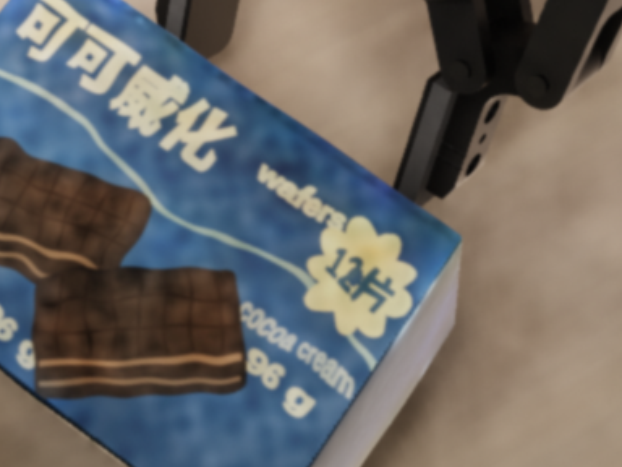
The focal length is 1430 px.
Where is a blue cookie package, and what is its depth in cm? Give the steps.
Pixel: (132, 261)
Endpoints: (50, 411), (280, 109)
Span in the image = √((280 - 50)² + (411 - 109)²) = 380 px
Real span ≈ 8.7 cm
Depth = focal length · real span / span in the image = 1430 · 8.7 / 380 = 32.7 cm
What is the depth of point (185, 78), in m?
0.337
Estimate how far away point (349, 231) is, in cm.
32.4
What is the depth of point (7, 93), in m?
0.334
